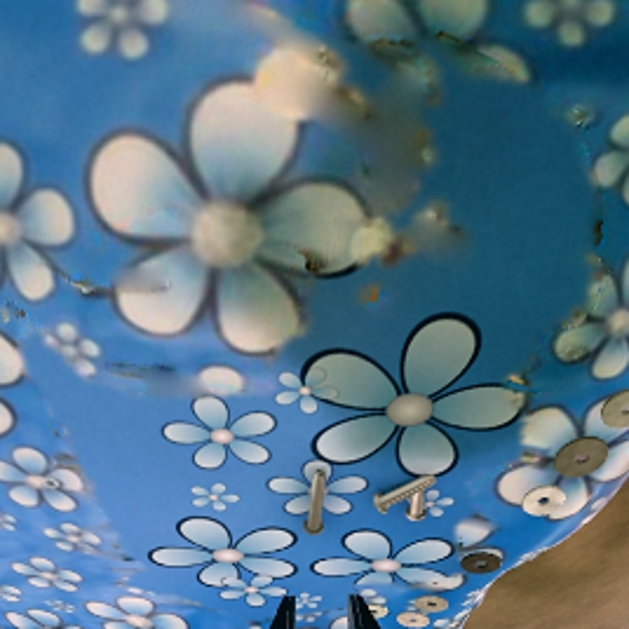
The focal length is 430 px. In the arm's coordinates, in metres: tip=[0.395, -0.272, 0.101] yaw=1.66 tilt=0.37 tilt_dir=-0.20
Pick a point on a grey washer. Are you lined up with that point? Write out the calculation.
Grey washer: at (611, 409)
Where the gripper would land: (338, 411)
Gap right in the picture ≈ 0.085 m
Gap up in the picture ≈ 0.009 m
Picture right, in the arm's axes = (cos(yaw), sin(yaw)) = (cos(1.66), sin(1.66)) = (-0.089, 0.996)
Picture up, in the arm's axes = (-sin(yaw), cos(yaw)) = (-0.996, -0.089)
Move = gap right × picture right + gap up × picture up = 0.085 × (-0.089, 0.996) + 0.009 × (-0.996, -0.089) = (-0.017, 0.084) m
Target = tip + move = (0.395, -0.272) + (-0.017, 0.084) = (0.378, -0.188) m
Distance to move = √((-0.017)² + 0.084²) = 0.086 m
Lined up (within 0.02 m)? 0.086 ≥ 0.02, so no
